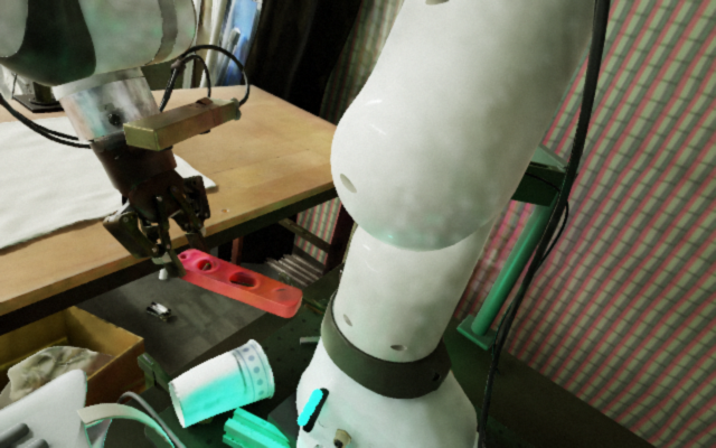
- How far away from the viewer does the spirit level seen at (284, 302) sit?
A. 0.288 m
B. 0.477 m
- B. 0.477 m
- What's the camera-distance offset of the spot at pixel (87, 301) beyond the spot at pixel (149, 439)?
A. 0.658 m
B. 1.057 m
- B. 1.057 m
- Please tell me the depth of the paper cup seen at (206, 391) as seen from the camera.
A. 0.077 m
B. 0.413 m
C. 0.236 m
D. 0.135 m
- B. 0.413 m
